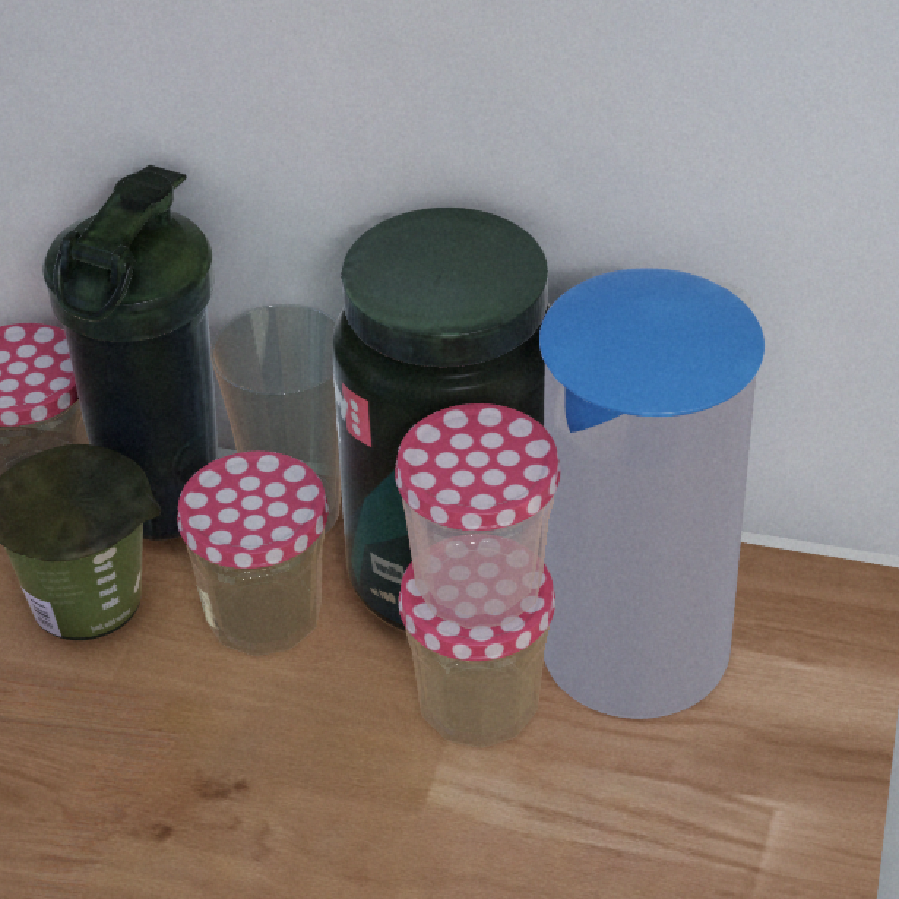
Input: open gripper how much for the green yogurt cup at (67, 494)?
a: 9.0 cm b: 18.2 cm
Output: a
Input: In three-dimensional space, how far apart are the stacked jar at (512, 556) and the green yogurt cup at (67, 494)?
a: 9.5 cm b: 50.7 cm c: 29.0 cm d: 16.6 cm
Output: c
